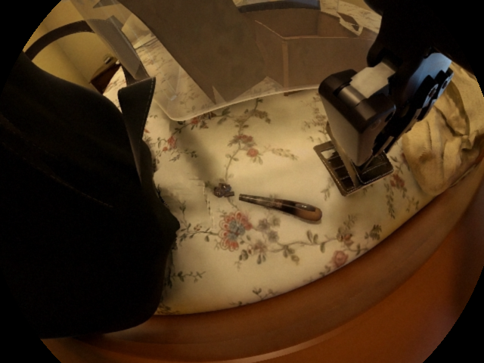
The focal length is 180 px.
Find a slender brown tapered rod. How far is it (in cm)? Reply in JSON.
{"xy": [313, 212], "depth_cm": 16.4}
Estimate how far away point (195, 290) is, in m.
0.159
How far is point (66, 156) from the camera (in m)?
0.075
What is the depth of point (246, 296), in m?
0.159
